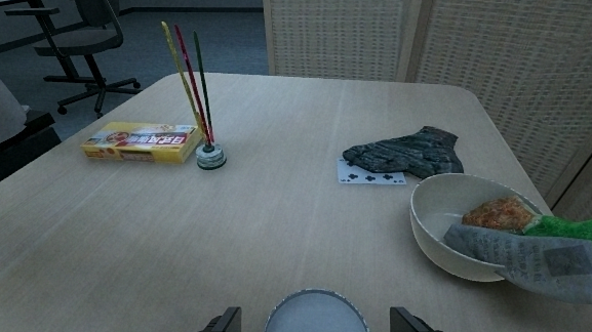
### Measured only along the gripper's pointing direction, how far away from the fingertips is the dark crumpled cloth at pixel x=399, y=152?
8.4 inches

### Is 11 inches more than the distance from the fingertips to the grey flat packet? Yes or no?
Yes

### Checking alignment with the yellow food box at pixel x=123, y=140: does the arm go left or right?
Left

### From the jaws, how far left or right is the spot at pixel x=10, y=298?
10.6 inches to the left

### can u tell if the playing card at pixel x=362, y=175 is left or right of gripper
Right

### How far ahead of the fingertips is the spot at pixel x=10, y=298, measured along the gripper's pointing direction?
3.6 inches

